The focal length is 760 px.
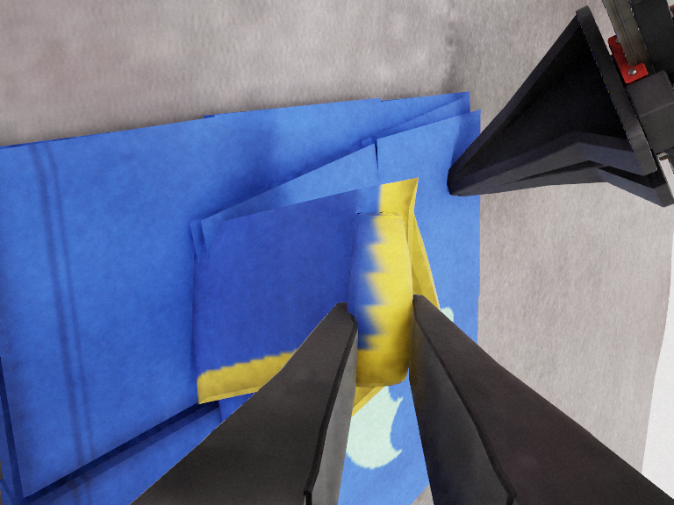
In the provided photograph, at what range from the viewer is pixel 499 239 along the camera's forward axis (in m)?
0.412

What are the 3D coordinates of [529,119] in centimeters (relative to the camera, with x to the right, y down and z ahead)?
(7.5, -5.2, 29.8)

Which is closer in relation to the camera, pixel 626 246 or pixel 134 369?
pixel 134 369

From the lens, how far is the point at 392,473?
31.1 cm

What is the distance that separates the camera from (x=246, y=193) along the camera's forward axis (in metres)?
0.227

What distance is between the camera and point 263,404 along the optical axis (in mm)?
113

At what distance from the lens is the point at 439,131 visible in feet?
0.997

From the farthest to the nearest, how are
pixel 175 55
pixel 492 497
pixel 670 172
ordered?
pixel 670 172
pixel 175 55
pixel 492 497

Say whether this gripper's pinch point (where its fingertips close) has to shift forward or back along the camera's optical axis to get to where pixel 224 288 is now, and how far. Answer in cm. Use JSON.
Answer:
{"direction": "forward", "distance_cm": 4.3}

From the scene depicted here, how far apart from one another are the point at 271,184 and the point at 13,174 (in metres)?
0.087

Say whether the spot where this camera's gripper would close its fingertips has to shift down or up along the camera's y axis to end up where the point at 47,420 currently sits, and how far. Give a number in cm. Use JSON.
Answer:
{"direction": "down", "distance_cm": 2.7}

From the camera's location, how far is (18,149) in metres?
0.167

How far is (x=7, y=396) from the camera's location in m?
0.173

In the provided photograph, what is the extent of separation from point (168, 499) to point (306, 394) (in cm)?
3.1

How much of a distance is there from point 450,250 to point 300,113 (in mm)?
109

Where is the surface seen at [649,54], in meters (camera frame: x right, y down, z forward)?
(0.101, -0.064, 0.246)

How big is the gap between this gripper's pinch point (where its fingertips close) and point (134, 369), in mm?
75

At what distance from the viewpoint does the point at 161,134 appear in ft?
0.651

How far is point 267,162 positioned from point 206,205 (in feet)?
0.091

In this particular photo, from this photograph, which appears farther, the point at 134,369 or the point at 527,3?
the point at 527,3

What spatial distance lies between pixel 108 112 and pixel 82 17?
23mm

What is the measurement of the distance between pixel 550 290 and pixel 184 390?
0.330 meters

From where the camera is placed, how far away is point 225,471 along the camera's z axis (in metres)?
0.095

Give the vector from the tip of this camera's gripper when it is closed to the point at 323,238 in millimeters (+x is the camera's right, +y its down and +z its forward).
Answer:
(-11, -16, 16)

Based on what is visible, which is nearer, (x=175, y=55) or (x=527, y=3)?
(x=175, y=55)

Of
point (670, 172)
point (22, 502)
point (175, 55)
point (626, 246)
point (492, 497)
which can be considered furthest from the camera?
point (670, 172)

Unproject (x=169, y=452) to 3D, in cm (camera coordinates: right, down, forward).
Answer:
(-4.7, 5.7, 21.6)
